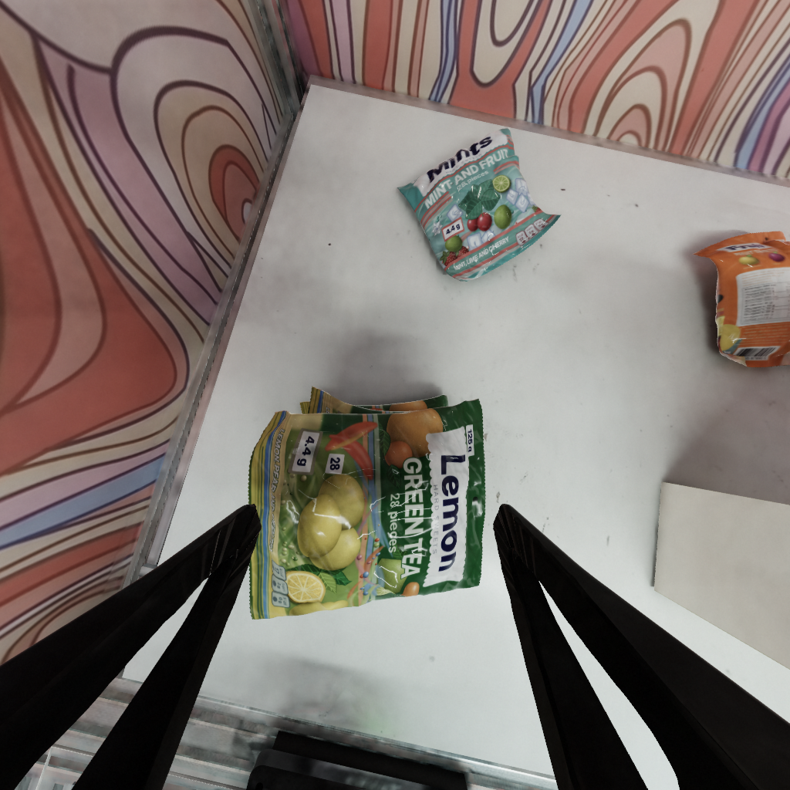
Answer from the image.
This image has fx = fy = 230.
please estimate depth for the teal snack bag at (472, 194)
Give it in inches. -> Approx. 9.7 inches
In this wrist-cam shot, is the yellow-green snack bag at (401, 479) right of the fingers? Reply YES or NO. -> YES
Operator question: how far should I jog the arm left/right and up/down to center on the teal snack bag at (472, 194) (inches)? -> Right 3.8 inches, up 6.6 inches
How far should you strafe to line up with the spot at pixel (713, 339) (inches)? -> Right 15.3 inches
What left-right shift would put the TCP in line with the spot at pixel (418, 568) (inches)? -> Right 0.9 inches
